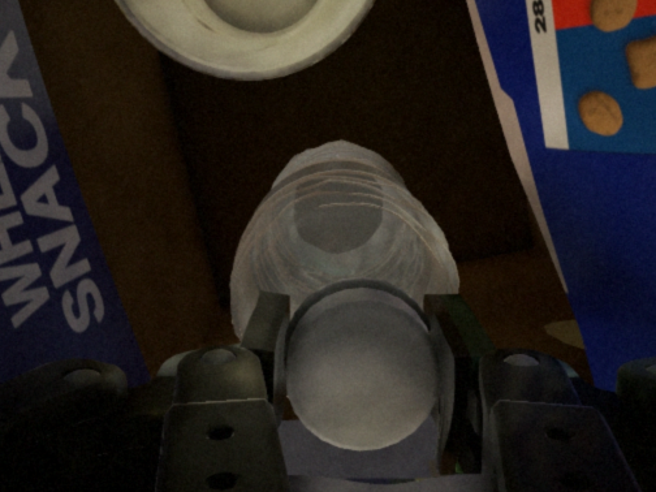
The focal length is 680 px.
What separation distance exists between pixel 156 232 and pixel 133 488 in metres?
0.185

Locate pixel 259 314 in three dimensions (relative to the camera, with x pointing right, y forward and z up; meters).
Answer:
(-0.012, 0.124, -0.012)

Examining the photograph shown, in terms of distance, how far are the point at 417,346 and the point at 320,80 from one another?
0.720ft

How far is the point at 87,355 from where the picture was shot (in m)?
0.165

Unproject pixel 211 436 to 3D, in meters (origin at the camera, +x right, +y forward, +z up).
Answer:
(-0.012, 0.069, -0.019)

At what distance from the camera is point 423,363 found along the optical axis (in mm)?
123

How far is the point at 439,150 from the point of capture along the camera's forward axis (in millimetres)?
324

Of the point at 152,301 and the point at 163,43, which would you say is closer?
the point at 163,43

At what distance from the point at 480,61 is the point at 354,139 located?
0.068 metres

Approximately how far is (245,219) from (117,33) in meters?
0.103

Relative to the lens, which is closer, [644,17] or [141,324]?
[644,17]

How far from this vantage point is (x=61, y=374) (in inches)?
3.66

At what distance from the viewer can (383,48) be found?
1.034ft

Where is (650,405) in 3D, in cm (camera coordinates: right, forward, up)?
(4.2, 8.9, -2.1)

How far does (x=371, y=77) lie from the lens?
1.044 ft

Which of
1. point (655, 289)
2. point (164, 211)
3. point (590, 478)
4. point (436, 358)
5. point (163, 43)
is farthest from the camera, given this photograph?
point (164, 211)

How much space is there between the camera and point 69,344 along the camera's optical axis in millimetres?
158

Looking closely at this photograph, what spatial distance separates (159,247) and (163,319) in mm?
33

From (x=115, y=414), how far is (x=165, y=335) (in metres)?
0.159

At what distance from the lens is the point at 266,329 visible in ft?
0.379

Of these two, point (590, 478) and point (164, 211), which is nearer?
point (590, 478)

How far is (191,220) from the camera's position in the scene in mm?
324

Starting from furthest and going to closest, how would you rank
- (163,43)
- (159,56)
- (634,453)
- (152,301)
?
1. (159,56)
2. (152,301)
3. (163,43)
4. (634,453)
